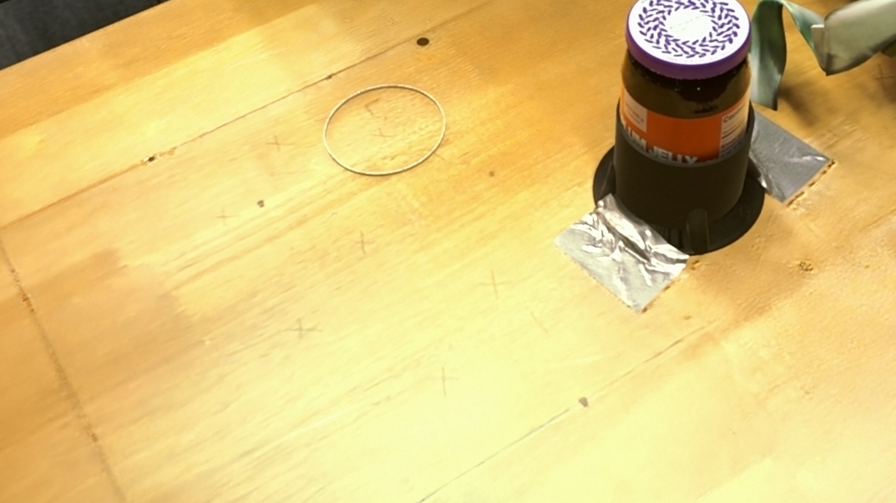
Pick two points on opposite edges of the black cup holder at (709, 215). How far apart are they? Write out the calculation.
True size ≈ 10.0 cm
Opposite edges: (593, 174), (758, 178)
Size in the image = √((758 - 593)² + (178 - 174)²) = 165 px
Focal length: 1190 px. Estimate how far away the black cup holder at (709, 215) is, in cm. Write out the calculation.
Depth = focal length · true size / size in the image = 1190 · 10.0 / 165 = 72.1 cm
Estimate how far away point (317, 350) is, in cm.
65.8
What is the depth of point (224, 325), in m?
0.67
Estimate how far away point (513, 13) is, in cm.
84.2
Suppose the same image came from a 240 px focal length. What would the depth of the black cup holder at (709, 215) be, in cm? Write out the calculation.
Depth = focal length · true size / size in the image = 240 · 10.0 / 165 = 14.5 cm
